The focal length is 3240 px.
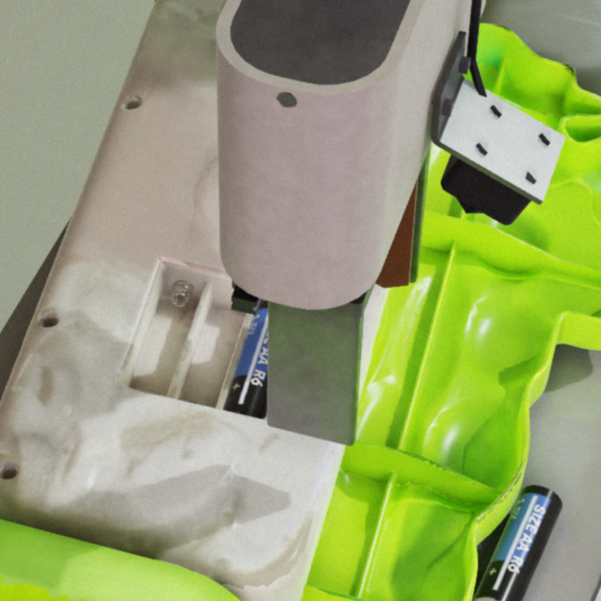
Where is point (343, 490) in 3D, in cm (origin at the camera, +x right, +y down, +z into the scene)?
(1.4, 6.0, 102.6)

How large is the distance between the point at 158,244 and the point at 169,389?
0.184ft

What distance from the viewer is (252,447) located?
989 mm

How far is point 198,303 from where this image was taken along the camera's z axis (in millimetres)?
1047

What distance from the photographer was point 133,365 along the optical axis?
1.021m

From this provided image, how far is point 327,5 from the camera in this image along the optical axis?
0.834m

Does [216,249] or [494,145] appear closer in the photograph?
[494,145]

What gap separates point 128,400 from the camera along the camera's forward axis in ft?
3.273

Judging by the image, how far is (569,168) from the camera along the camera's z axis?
1.117 metres

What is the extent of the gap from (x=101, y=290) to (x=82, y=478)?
0.248 ft

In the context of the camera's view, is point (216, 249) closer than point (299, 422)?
No

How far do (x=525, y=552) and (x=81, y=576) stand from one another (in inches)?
5.90

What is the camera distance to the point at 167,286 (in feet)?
3.430

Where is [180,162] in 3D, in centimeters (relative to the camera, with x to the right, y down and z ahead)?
(-4.0, -4.5, 106.6)

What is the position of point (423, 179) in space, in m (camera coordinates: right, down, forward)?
(0.037, -0.037, 0.980)

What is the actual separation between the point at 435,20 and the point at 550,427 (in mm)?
232

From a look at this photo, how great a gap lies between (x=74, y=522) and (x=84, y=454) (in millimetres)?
25

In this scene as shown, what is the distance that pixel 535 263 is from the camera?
3.574ft

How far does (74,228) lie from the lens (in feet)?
3.433

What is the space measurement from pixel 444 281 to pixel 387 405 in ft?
0.172
